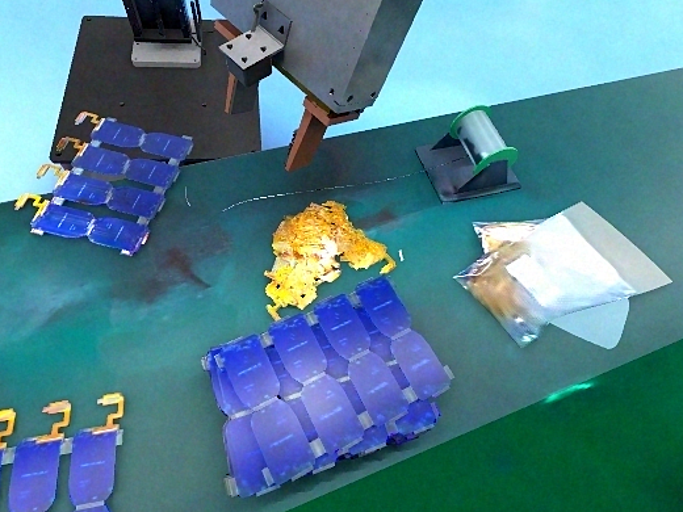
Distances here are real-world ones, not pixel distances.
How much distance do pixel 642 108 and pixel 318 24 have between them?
2.009ft

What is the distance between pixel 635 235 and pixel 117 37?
4.191 feet

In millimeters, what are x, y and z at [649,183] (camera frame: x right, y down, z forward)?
(417, -98, 562)

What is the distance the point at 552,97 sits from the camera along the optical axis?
0.623 meters

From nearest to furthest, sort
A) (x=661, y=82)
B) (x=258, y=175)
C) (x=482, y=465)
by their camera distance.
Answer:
(x=482, y=465)
(x=258, y=175)
(x=661, y=82)

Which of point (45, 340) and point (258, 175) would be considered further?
point (258, 175)

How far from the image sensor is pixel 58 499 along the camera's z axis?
0.308 m

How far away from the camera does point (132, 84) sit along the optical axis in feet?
3.411

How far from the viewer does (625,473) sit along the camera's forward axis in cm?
37.5

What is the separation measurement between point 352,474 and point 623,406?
28.1cm

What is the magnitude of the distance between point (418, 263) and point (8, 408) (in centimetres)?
40.4

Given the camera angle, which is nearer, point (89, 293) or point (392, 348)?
point (392, 348)

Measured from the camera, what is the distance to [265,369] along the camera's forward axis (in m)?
0.322

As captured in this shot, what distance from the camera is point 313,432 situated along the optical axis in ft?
1.010

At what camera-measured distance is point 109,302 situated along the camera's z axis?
388mm

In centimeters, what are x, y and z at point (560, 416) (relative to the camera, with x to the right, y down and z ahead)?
(21.2, 15.6, 39.2)

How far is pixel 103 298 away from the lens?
38.9cm
